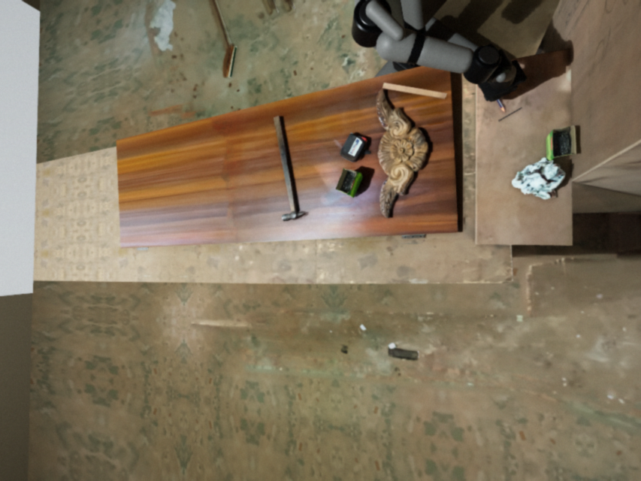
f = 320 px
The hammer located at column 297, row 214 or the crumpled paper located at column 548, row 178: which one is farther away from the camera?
hammer
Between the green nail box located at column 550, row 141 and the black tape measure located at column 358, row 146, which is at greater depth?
black tape measure
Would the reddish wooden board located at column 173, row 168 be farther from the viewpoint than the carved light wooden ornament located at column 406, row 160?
yes
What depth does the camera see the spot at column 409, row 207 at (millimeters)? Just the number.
1048
